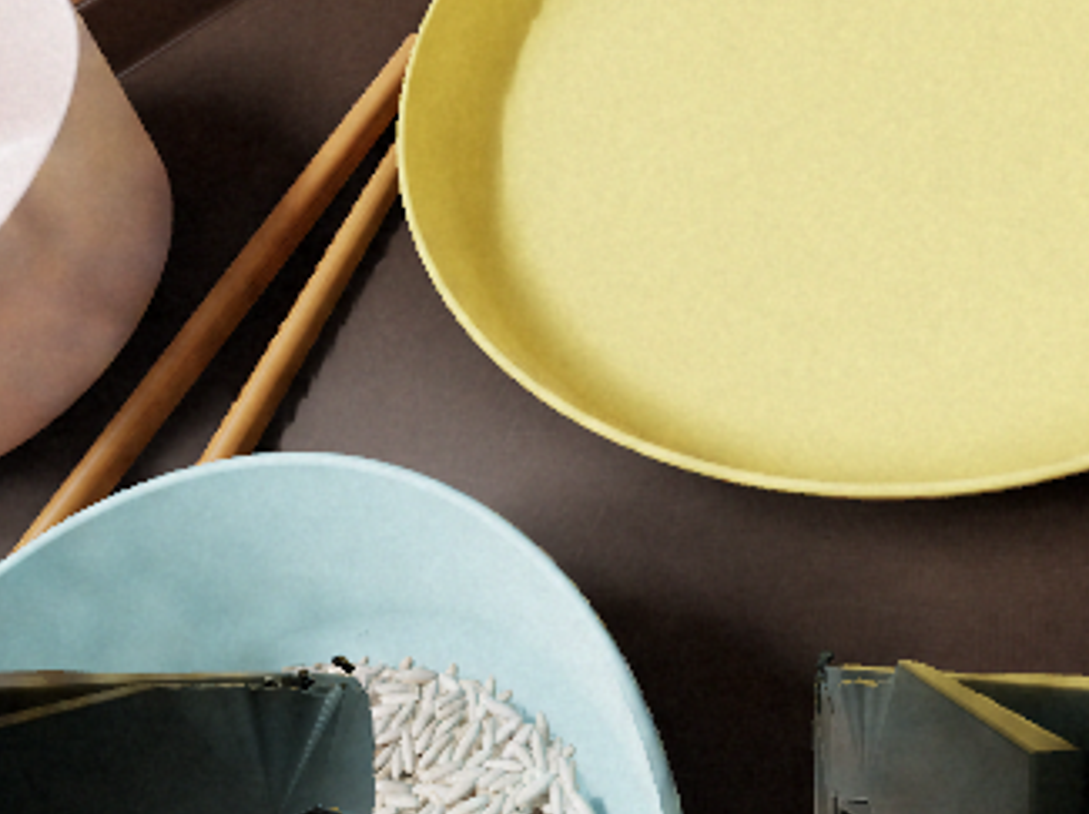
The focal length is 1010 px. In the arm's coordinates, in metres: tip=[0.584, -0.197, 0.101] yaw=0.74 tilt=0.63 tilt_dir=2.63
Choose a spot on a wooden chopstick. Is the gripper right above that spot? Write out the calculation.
Wooden chopstick: pixel (132, 440)
Where the gripper would land: (657, 801)
Offset right in the image ~ -0.112 m
Offset up in the image ~ 0.070 m
Image right, in the arm's axes = (cos(yaw), sin(yaw)) = (cos(0.74), sin(0.74)) = (0.738, 0.674)
Image up, in the arm's axes = (-sin(yaw), cos(yaw)) = (-0.674, 0.738)
Move = offset right * image right + offset up * image up = -0.112 * (0.738, 0.674) + 0.070 * (-0.674, 0.738) = (-0.130, -0.024) m
Target = tip + move = (0.584, -0.197) + (-0.130, -0.024) = (0.454, -0.221) m
Length of the move = sqrt((-0.130)**2 + (-0.024)**2) = 0.132 m
Lined up (within 0.02 m)? 0.132 >= 0.02, so no
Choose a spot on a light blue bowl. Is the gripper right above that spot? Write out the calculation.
Light blue bowl: pixel (289, 584)
Where the gripper would land: (657, 801)
Offset right in the image ~ -0.062 m
Offset up in the image ~ 0.033 m
Image right, in the arm's axes = (cos(yaw), sin(yaw)) = (cos(0.74), sin(0.74)) = (0.738, 0.674)
Image up, in the arm's axes = (-sin(yaw), cos(yaw)) = (-0.674, 0.738)
Move = offset right * image right + offset up * image up = -0.062 * (0.738, 0.674) + 0.033 * (-0.674, 0.738) = (-0.068, -0.017) m
Target = tip + move = (0.584, -0.197) + (-0.068, -0.017) = (0.516, -0.214) m
Length of the move = sqrt((-0.068)**2 + (-0.017)**2) = 0.070 m
Lined up (within 0.02 m)? 0.070 >= 0.02, so no
